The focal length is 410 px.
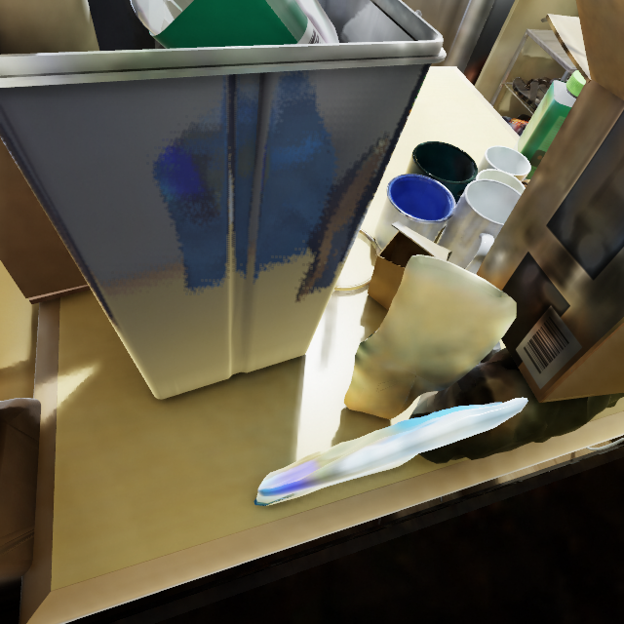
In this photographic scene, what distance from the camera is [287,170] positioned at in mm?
241

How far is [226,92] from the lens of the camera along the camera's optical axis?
7.38 inches

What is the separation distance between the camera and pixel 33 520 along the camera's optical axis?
367 millimetres

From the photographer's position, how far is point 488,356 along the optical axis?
53.0 cm

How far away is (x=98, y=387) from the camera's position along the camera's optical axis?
0.45 m

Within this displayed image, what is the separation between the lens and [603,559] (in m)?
1.19

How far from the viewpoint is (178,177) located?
0.22 meters

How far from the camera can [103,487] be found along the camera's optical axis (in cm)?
39.3

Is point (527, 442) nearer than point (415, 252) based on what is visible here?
Yes

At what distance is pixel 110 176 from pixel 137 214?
0.094 feet

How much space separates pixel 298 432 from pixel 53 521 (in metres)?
0.24

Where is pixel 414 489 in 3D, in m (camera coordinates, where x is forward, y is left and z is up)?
(0.435, -0.110, -0.189)

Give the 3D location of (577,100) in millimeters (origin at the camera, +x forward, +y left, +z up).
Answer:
(323, -210, 167)

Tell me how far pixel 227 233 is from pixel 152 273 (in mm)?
57

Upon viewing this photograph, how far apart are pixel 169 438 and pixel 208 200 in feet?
0.94

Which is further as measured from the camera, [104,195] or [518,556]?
[518,556]

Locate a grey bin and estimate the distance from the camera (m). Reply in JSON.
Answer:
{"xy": [268, 208], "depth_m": 0.262}

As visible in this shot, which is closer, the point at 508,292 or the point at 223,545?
the point at 223,545
